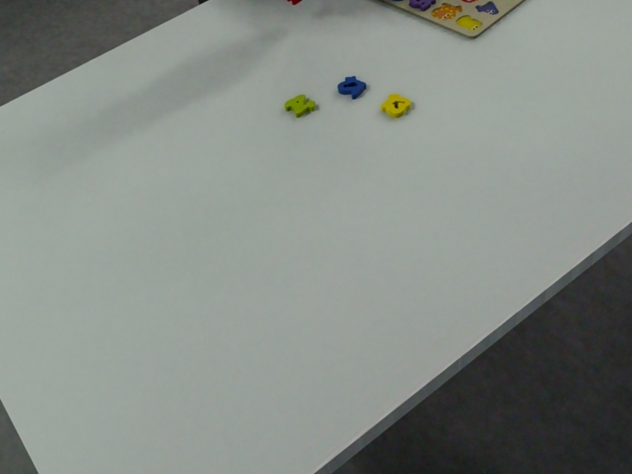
(1) So how far away from us is the spot at (89, 78) in this picture, in millimeters? Number only.
Solution: 1131
(2) From the camera, how far is the spot at (301, 116), in millimeters? Number only.
Solution: 1007
(3) how far away is the spot at (567, 374) from the spot at (301, 116)
Answer in millimeters. Number only.
Solution: 917
(4) What distance is the spot at (600, 224) from the camera at, in millimeters? Number only.
Solution: 822
(5) Work out whether the spot at (517, 268) or the spot at (567, 374) is the more distant one.
Solution: spot at (567, 374)
(6) What's the depth of the spot at (280, 4) in this frame, in millimeters? Number only.
Solution: 1192
(7) Give me the depth of the spot at (151, 13). Answer in millimeters. Number only.
Solution: 2740
